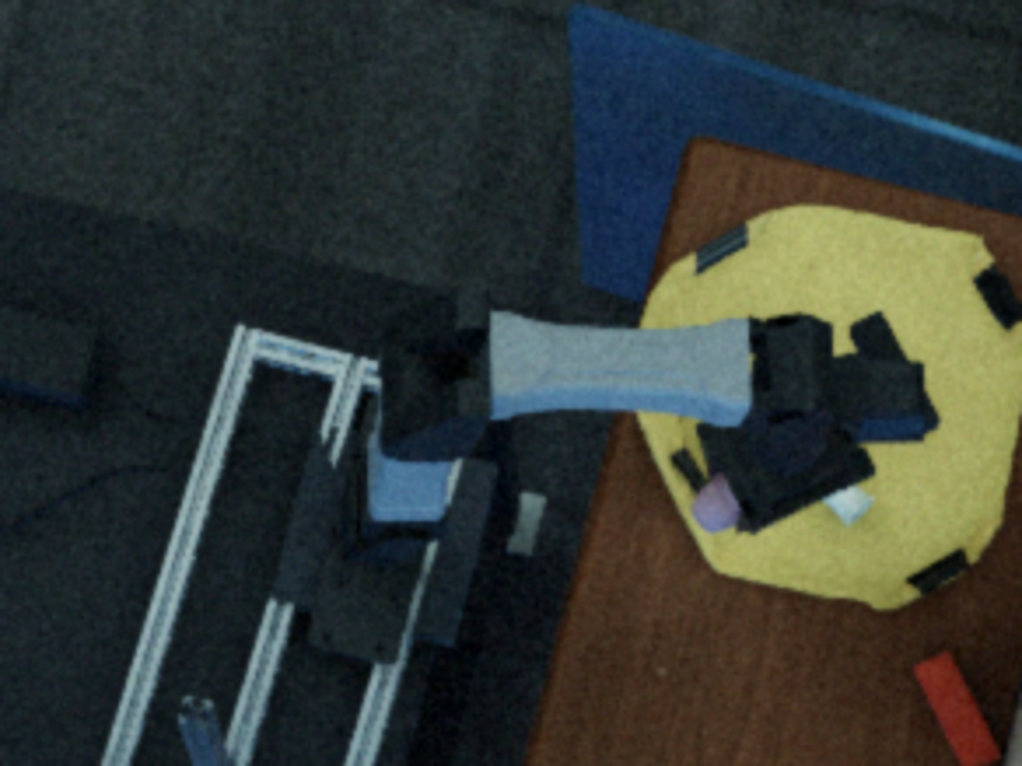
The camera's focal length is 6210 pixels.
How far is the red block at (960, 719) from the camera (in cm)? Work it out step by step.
Actual span ≈ 8.7 cm
Edges: (931, 661), (983, 765)
Apparent span = √((983 − 931)² + (765 − 661)²) = 116 px
Depth = focal length × actual span / apparent span = 6210 × 8.7 / 116 = 465.7 cm
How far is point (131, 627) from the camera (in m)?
4.64
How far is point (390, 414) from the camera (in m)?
4.24
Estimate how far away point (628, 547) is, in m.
4.58
